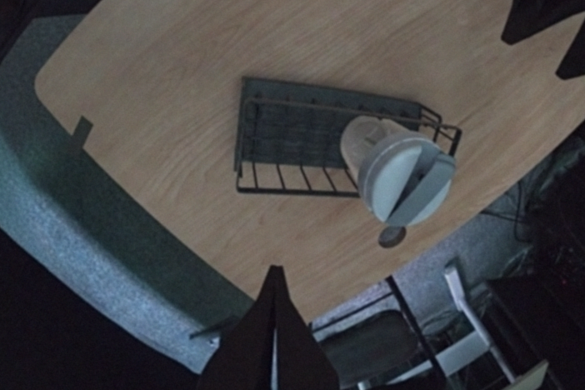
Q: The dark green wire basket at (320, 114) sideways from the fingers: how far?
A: Taken left-right from the claw, the dark green wire basket is located 0.039 metres right.
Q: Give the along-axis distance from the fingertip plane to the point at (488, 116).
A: For the fingertips to be even with the point at (488, 116), the arm must advance 0.301 metres.
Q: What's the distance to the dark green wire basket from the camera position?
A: The distance between the camera and the dark green wire basket comes out to 0.366 metres.
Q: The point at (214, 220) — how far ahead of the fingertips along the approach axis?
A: The fingertips would come level with the point at (214, 220) after a forward move of 0.253 metres.
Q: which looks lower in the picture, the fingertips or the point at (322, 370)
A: The point at (322, 370) is lower in the picture.
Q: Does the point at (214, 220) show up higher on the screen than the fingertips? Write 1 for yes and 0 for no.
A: 1.
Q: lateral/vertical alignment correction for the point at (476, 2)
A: The end effector points straight at the point at (476, 2) after shifting 0.254 metres right and 0.216 metres up.
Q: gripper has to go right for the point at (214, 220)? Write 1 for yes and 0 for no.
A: 0
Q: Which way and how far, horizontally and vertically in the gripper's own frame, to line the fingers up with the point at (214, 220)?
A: In the gripper's own frame, pointing the fingers straight at the point at (214, 220) calls for a shift of 0.099 metres left and 0.091 metres down.
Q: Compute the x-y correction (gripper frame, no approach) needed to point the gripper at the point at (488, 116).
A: The in-plane displacement from the gripper axis to the point at (488, 116) amounts to 0.308 metres right and 0.054 metres up.
